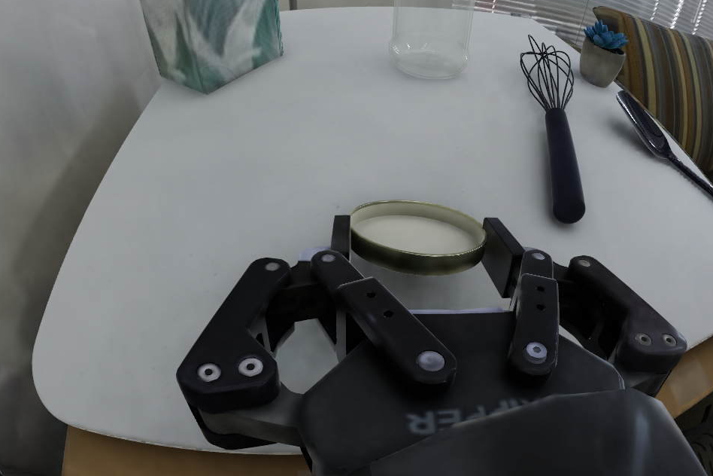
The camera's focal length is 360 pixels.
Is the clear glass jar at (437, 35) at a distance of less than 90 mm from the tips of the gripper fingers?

nope

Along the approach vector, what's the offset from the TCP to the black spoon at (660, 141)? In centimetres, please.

13.2

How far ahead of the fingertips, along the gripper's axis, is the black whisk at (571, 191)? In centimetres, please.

3.6

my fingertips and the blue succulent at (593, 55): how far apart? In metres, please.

0.373

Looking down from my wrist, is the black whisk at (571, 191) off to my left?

nope

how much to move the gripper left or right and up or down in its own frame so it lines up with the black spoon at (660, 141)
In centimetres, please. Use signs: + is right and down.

(30.0, -3.4)

